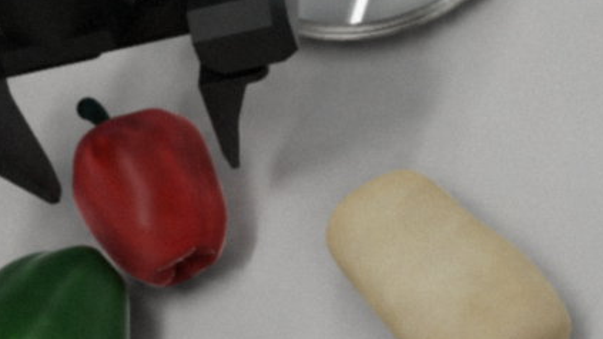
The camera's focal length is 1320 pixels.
The red bell pepper seen at (151, 164) is at a depth of 58.6 centimeters.
In camera coordinates, the bread has a depth of 52.0 centimeters.
The red bell pepper seen at (151, 164) has a width of 7.1 centimeters.
